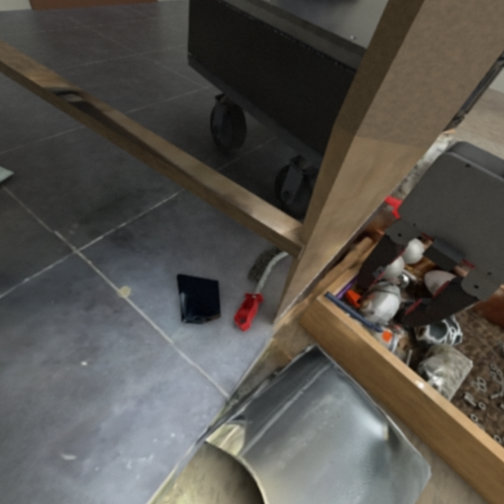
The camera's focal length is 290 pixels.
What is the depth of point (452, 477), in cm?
45.3
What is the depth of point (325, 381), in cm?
42.9
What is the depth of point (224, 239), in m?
0.68
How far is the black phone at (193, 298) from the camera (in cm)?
56.5
